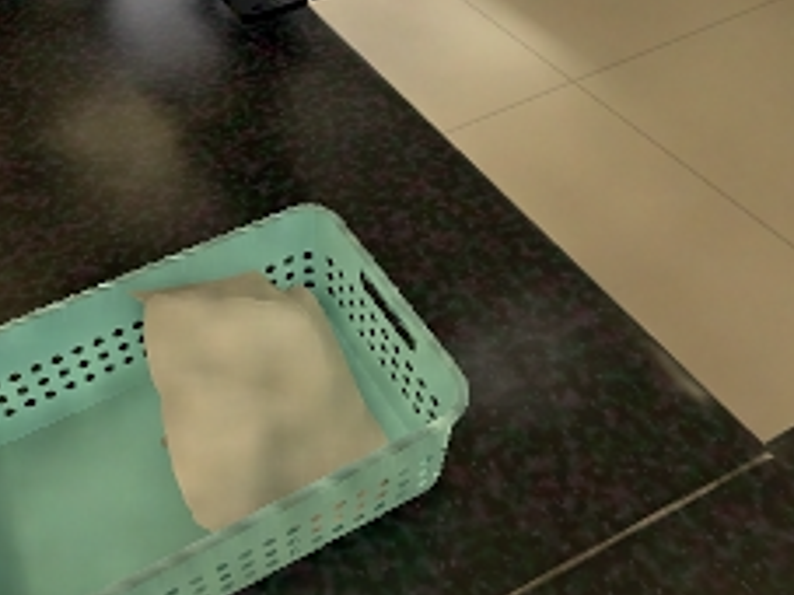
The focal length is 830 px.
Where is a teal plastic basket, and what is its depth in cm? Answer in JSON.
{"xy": [89, 453], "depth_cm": 50.1}
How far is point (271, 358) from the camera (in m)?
0.485
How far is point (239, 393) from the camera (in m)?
0.465
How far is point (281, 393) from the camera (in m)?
0.482
